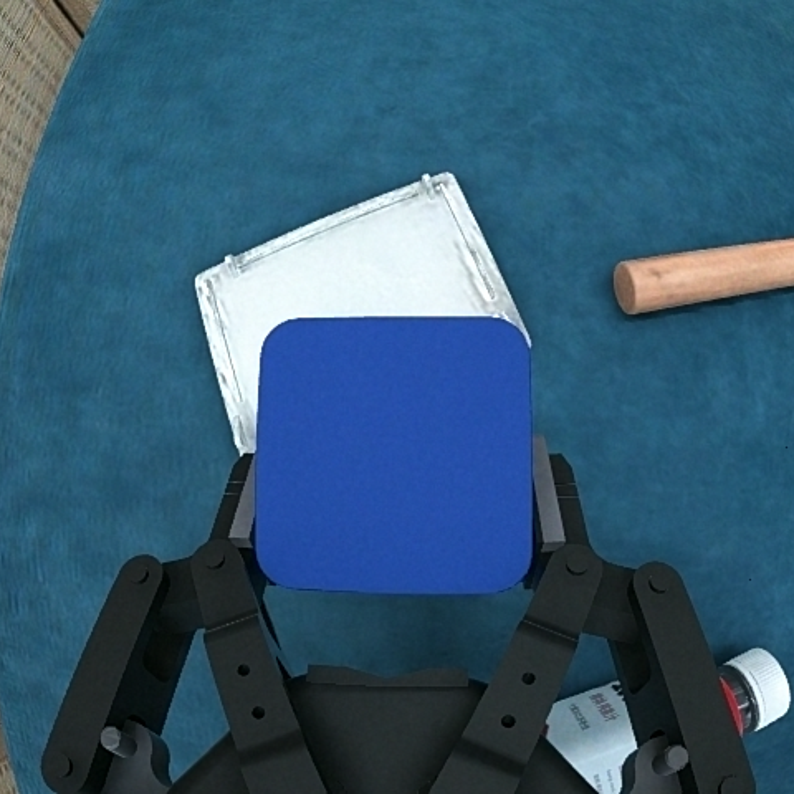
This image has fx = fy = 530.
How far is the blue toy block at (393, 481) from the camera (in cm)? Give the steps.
Physical size ~ 5.9 cm
Opposite edges: (393, 316), (393, 593)
Apparent size = 593 - 316 = 277 px
Depth = focal length * physical size / apparent size = 530 * 5.9 / 277 = 11.3 cm
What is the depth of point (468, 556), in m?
0.107
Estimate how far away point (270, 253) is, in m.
0.248
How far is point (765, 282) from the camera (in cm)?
23.5
